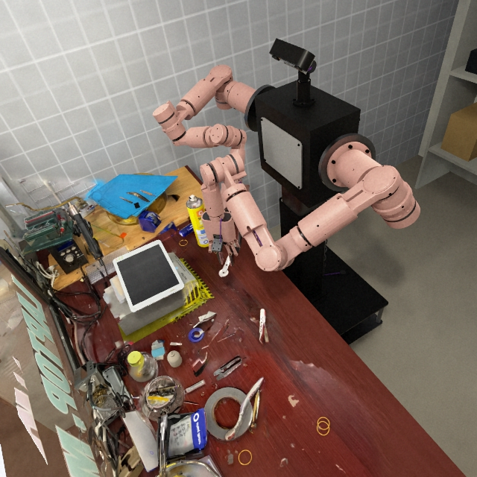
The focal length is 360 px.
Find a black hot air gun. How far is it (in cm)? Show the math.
Pixel: (85, 229)
Edge pixels: (69, 202), (99, 257)
Span in pixels = sqrt((99 - 69)^2 + (257 - 202)^2) = 63 px
Actual span: about 25.1 cm
Distance = focal length * actual span / span in pixels = 360 * 25.1 / 63 = 143.4 cm
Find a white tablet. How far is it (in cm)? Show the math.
Pixel: (153, 271)
Edge pixels: (121, 286), (172, 263)
Span in pixels = sqrt((172 - 121)^2 + (286 - 263)^2) = 56 px
Actual span: about 17.5 cm
Distance = focal length * actual span / span in pixels = 360 * 17.5 / 56 = 112.5 cm
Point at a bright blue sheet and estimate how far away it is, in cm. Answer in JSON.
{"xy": [118, 205], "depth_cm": 157.4}
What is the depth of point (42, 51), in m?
1.305
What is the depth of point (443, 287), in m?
2.050
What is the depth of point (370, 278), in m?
2.154
